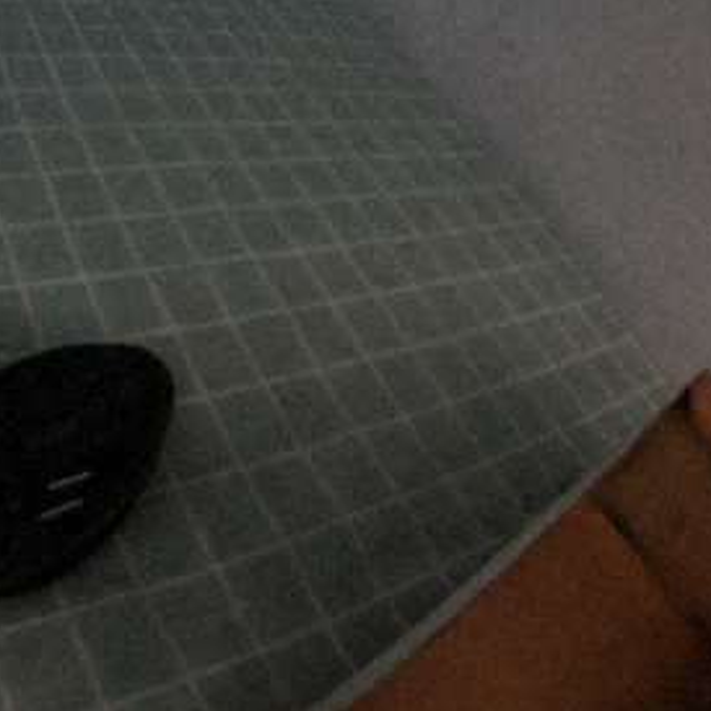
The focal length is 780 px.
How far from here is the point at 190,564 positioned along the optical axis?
35.9 centimetres

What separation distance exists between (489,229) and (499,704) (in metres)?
0.41

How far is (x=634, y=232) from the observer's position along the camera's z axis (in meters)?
0.65

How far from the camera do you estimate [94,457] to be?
0.32 meters

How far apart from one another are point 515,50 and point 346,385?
0.42 metres

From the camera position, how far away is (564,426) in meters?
0.54

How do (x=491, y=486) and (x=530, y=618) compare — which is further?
(x=491, y=486)

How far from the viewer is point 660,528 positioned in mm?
468

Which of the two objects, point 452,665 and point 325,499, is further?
point 325,499

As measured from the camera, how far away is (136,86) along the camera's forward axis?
571 mm

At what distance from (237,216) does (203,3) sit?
12.53 inches

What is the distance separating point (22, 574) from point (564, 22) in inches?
24.90

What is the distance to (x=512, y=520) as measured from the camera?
46.4 cm

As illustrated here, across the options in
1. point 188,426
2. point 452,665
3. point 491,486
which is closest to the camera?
point 452,665

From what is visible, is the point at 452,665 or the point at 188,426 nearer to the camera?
the point at 452,665

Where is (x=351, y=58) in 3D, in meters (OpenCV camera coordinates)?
(-0.001, -0.304, 0.760)

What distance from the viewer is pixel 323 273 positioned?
529 mm

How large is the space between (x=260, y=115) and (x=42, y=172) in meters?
0.21

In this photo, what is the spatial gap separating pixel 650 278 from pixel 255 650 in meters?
0.47

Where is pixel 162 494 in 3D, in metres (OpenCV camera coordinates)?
(-0.094, 0.070, 0.375)

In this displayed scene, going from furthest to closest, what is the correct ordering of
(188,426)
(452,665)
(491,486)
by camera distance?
(491,486) → (188,426) → (452,665)

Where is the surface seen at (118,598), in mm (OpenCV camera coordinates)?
(-104, 112, 329)

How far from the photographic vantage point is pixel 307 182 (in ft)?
1.93
